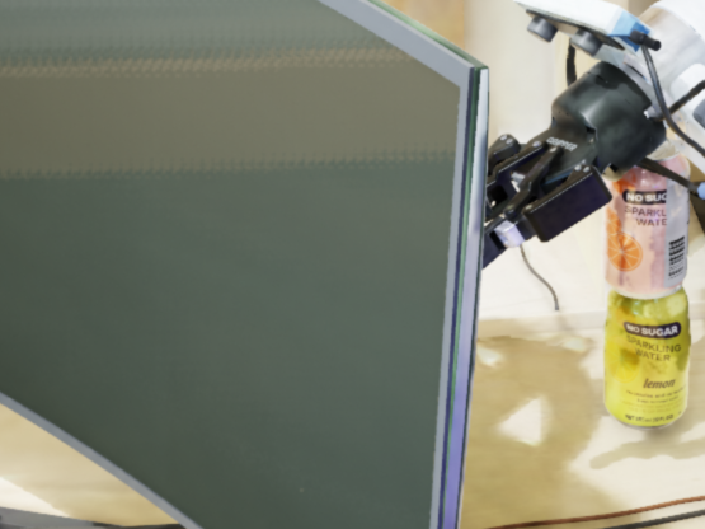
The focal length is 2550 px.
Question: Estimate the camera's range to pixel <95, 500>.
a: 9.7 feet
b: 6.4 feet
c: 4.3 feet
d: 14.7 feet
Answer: b

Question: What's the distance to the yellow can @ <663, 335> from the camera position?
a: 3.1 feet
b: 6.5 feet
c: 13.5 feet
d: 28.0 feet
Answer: b

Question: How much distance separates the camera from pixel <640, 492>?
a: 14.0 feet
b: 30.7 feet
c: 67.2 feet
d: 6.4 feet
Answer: d

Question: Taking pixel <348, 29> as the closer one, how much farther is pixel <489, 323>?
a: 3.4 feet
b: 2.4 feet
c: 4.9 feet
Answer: b

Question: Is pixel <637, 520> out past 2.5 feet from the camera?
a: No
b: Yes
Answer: b

